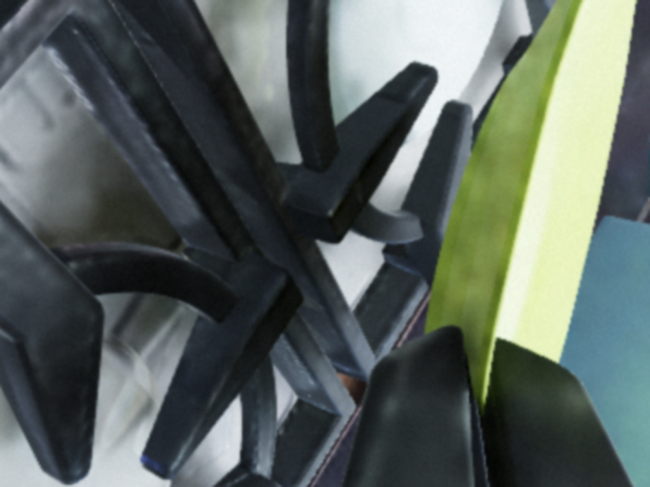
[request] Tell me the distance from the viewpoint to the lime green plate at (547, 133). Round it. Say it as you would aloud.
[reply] Fourteen centimetres
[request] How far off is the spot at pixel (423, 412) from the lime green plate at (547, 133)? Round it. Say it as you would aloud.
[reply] Seven centimetres
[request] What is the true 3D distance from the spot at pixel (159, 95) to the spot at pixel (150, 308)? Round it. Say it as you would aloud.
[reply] Five centimetres
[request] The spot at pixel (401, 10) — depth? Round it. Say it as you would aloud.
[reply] Eighteen centimetres
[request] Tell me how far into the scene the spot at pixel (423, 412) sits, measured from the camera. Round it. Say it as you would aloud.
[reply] Nine centimetres
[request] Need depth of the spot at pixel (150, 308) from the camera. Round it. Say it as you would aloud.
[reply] Sixteen centimetres
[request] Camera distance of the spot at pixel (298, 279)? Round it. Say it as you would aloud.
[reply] Eighteen centimetres
